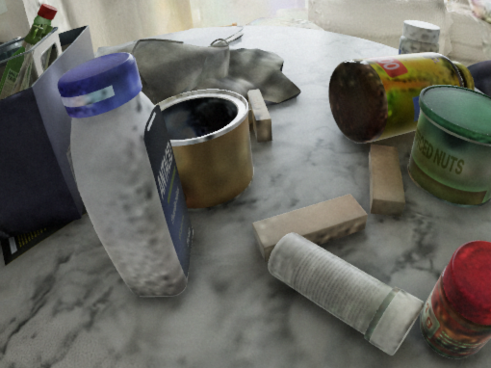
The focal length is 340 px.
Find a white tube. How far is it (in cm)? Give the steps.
Pixel: (334, 279)
Edges: (316, 303), (342, 260)
Size in pixels = sqrt((342 - 316)^2 + (303 - 260)^2) = 50 px
Real size: about 2.8 cm
Distance = focal length * real size / size in pixels = 340 * 2.8 / 50 = 19.0 cm
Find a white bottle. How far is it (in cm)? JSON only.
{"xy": [135, 182], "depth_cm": 14.1}
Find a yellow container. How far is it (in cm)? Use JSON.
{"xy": [362, 104], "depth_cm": 27.7}
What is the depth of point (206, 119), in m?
0.29
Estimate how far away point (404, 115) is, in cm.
27.9
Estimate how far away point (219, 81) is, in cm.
32.8
